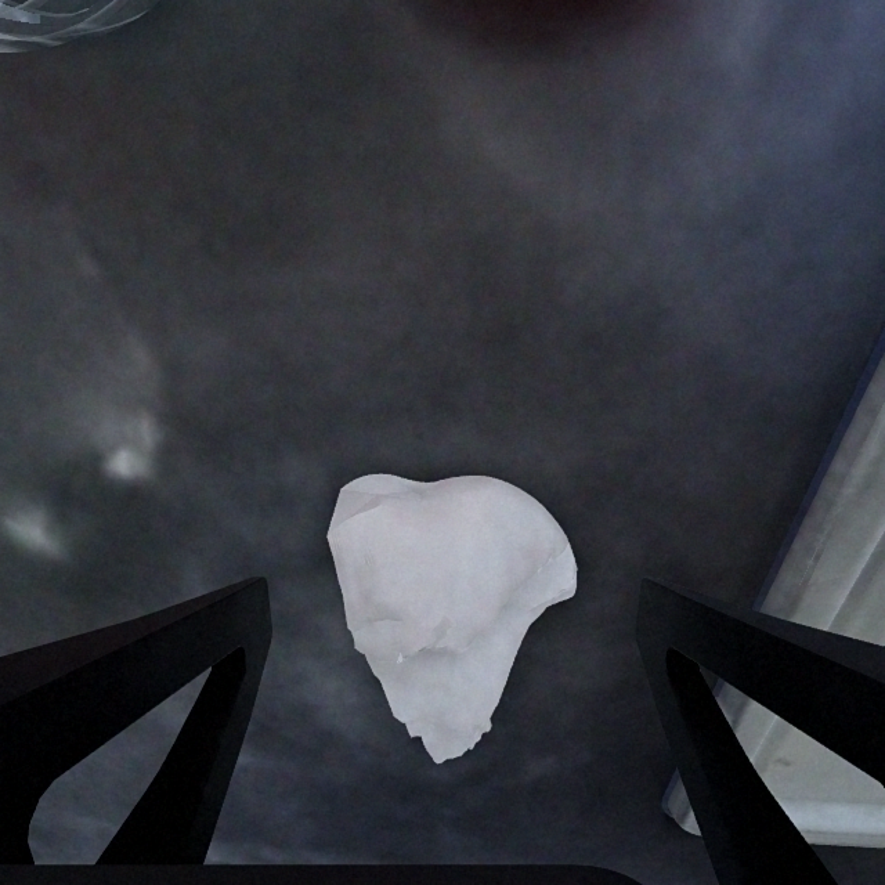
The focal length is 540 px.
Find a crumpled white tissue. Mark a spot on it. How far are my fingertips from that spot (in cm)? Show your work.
Where the fingertips would meet: at (453, 605), depth ≈ 11.1 cm
Crumpled white tissue: at (416, 618), depth ≈ 9.7 cm
Forward = object depth - fingertip depth = 9.7 - 11.1 = -1.4 cm
Right of the fingertips ≈ -0.7 cm
Down from the fingertips ≈ -0.2 cm
Total distance = √(forward² + right² + down²) = √((-1.4)² + (-0.7)² + (-0.2)²) = 1.6 cm
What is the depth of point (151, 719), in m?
0.16
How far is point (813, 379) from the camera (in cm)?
10.4
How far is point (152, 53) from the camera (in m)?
0.08
